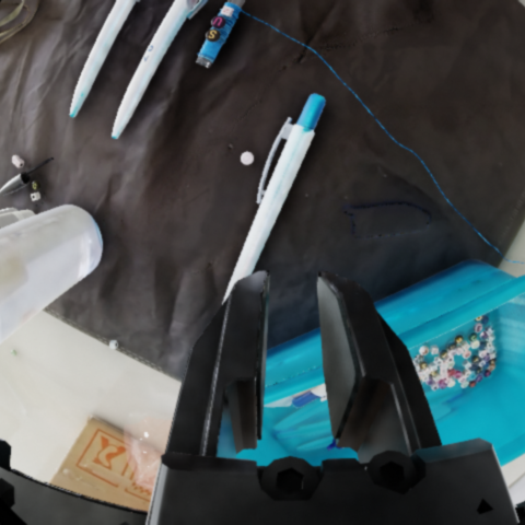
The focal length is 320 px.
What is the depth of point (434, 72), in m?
0.139
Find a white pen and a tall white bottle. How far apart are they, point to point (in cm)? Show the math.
White pen: at (281, 175), depth: about 15.6 cm
Tall white bottle: at (7, 261), depth: about 10.9 cm
Offset across the image: about 12.7 cm
Depth offset = 15.6 - 10.9 = 4.7 cm
Straight-line distance = sqrt(offset across the image^2 + depth offset^2) = sqrt(12.7^2 + 4.7^2) = 13.5 cm
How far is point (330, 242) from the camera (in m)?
0.179
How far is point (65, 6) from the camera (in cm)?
13.6
